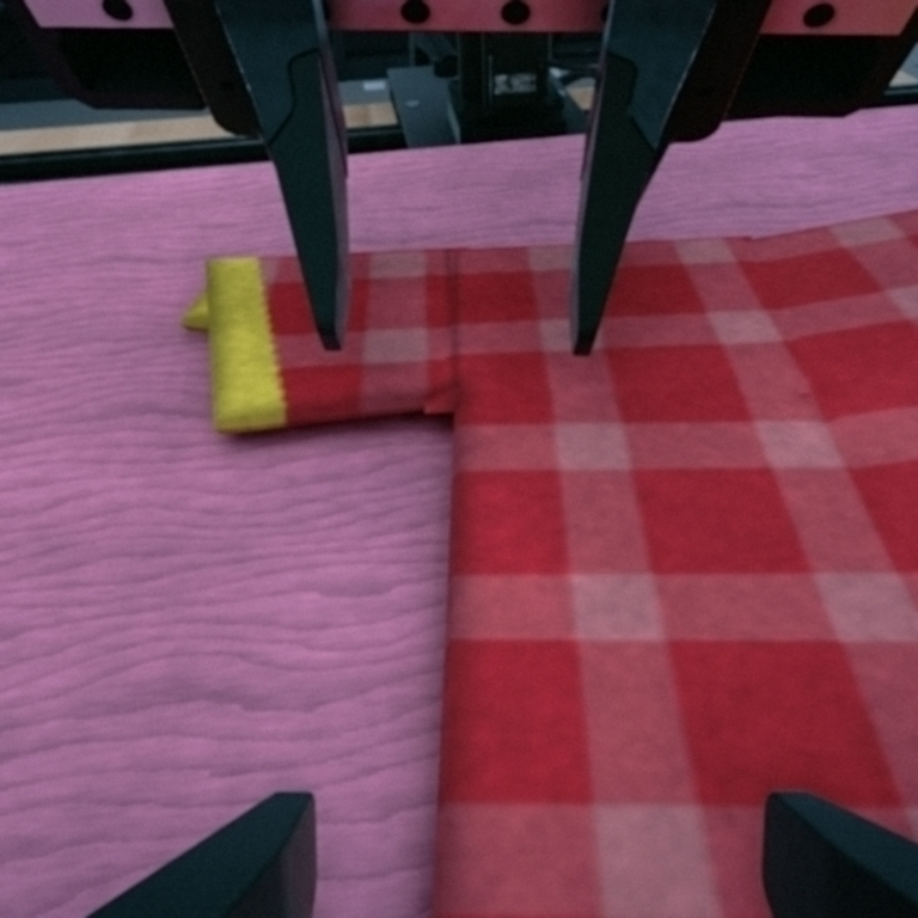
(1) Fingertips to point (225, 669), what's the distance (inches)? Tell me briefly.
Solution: Distance from the fingertips to point (225, 669): 2.9 in.
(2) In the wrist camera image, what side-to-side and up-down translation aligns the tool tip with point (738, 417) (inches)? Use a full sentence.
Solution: The alignment correction needed for point (738, 417) in the gripper's own frame is 1.9 in to the right and 1.3 in up.
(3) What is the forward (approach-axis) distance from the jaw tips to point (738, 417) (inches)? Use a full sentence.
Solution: In the pointing direction, the distance still to close between the jaws and point (738, 417) is 3.8 in.
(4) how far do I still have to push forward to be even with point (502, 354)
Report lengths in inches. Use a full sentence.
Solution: Along where the gripper points, the separation between its tips and point (502, 354) is 4.6 in.
